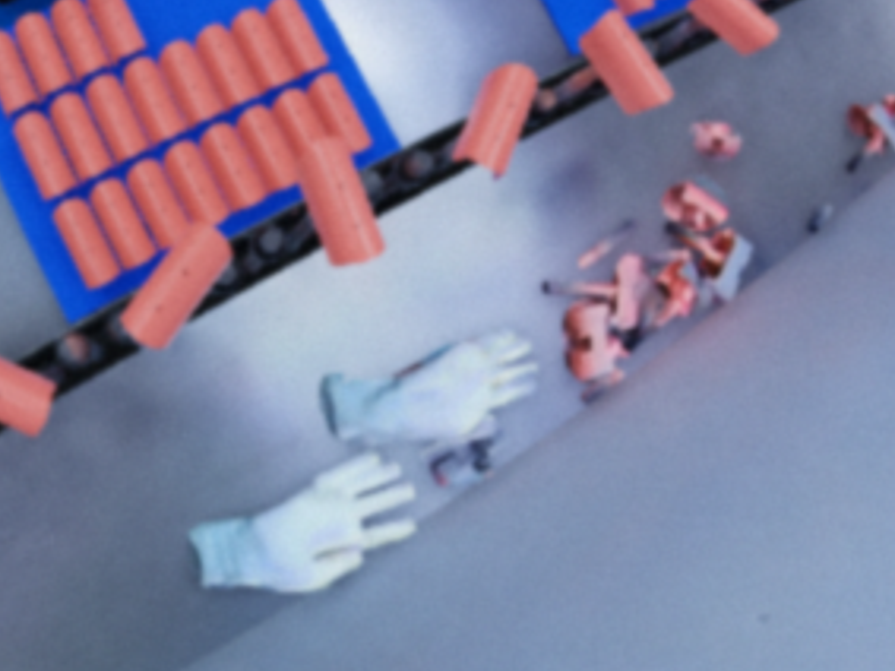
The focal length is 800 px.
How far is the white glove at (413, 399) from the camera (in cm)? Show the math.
True span ≈ 20.0 cm
Opposite edges: (326, 423), (537, 365)
Span in the image = √((537 − 326)² + (423 − 365)²) = 219 px
Distance = focal length × true span / span in the image = 800 × 20.0 / 219 = 73.1 cm
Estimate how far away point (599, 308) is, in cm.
76.2
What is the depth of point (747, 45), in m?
0.602
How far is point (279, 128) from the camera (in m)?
0.695
